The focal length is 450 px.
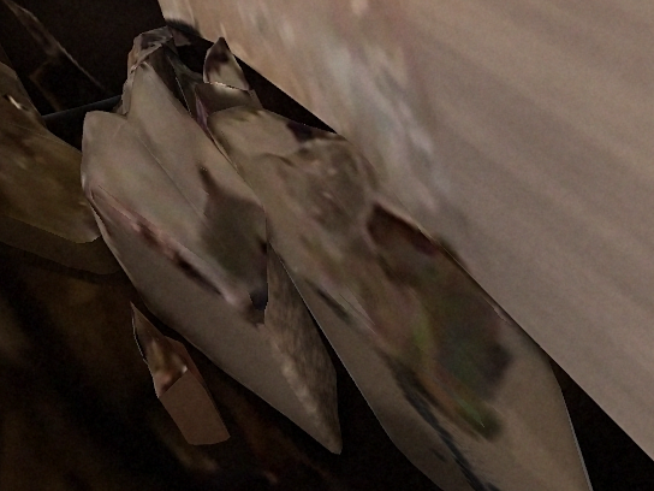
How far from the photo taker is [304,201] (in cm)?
17.9

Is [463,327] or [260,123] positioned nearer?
[463,327]

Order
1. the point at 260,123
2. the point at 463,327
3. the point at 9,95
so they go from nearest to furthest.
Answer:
the point at 463,327
the point at 260,123
the point at 9,95

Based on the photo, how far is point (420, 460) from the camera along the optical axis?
0.23 meters

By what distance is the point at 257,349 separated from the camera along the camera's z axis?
0.19 meters

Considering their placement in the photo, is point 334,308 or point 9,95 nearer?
point 334,308

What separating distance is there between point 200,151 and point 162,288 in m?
0.07

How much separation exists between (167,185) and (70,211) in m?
0.10

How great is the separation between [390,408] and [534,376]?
73mm

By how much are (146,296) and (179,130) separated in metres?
0.09

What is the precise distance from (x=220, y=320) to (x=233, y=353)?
2.4cm

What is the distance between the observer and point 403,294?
6.61 inches

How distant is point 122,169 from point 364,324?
0.12 metres

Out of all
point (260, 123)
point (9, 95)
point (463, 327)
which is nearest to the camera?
point (463, 327)

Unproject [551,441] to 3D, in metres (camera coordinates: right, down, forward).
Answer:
(0.072, 0.060, 0.154)

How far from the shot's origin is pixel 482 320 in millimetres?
164

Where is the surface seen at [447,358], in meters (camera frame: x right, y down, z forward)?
(0.042, 0.037, 0.162)

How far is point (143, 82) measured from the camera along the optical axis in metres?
0.19

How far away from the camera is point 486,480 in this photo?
0.616ft

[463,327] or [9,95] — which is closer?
[463,327]

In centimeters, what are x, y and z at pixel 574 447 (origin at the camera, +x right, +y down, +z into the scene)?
(8.0, 6.3, 15.5)

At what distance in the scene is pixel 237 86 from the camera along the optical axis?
215mm

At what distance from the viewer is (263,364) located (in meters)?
0.20
